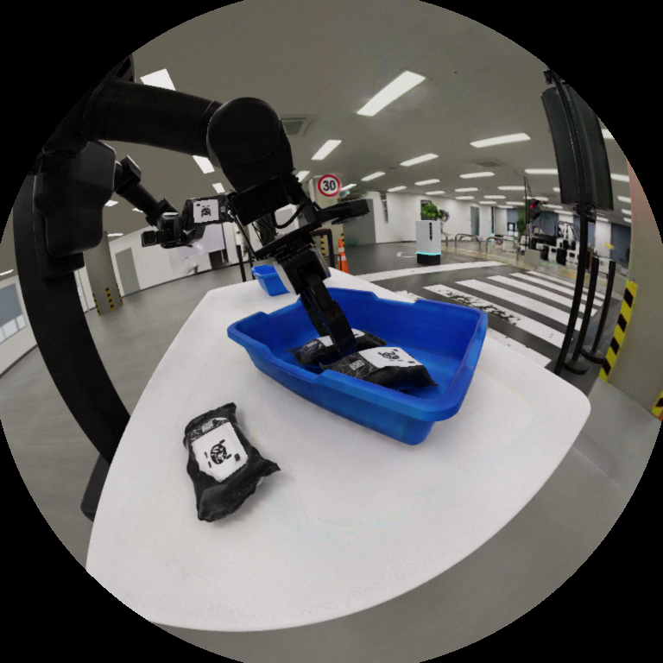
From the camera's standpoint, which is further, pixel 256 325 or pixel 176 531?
pixel 256 325

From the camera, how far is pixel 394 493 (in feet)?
0.531

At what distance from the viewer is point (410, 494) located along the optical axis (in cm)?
15.8

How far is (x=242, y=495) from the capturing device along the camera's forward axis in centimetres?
15.6

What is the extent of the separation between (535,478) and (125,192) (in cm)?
119.2

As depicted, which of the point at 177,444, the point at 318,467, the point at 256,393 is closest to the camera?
the point at 318,467

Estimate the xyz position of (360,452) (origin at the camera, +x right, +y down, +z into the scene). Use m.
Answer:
(0.028, 0.118, 0.208)

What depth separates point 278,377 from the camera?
0.295 m

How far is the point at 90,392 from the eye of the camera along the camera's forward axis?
432 mm

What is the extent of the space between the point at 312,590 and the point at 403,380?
0.221 meters

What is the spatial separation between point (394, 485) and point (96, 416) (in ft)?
2.837

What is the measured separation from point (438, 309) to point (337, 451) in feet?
0.828

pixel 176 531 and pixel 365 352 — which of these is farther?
pixel 365 352

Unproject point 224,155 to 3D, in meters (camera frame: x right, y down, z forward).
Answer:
(-0.100, -0.164, 0.162)

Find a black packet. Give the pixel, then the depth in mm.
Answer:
(211, 468), 171 mm

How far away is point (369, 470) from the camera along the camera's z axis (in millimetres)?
188

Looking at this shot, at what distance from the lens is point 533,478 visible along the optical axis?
13.0 centimetres

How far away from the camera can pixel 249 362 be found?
0.388 m
